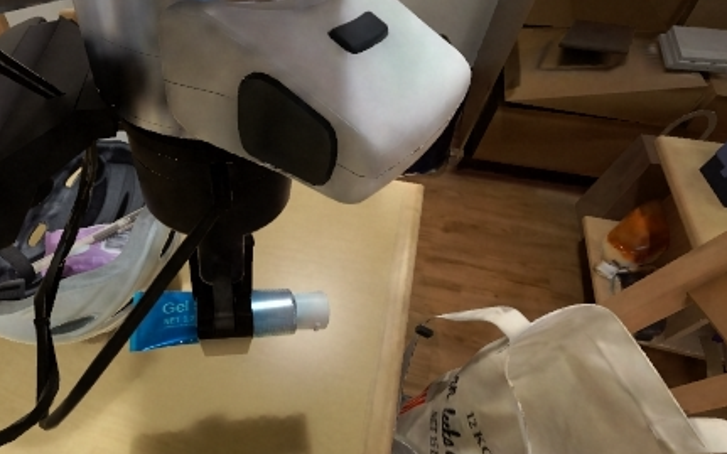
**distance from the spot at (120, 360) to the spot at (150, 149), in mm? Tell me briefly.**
I'd say 306 millimetres.

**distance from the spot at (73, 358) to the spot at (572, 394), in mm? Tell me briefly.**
I'd say 538 millimetres.

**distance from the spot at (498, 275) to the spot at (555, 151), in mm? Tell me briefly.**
I'd say 628 millimetres.

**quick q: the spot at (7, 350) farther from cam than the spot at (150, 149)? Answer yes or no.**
yes

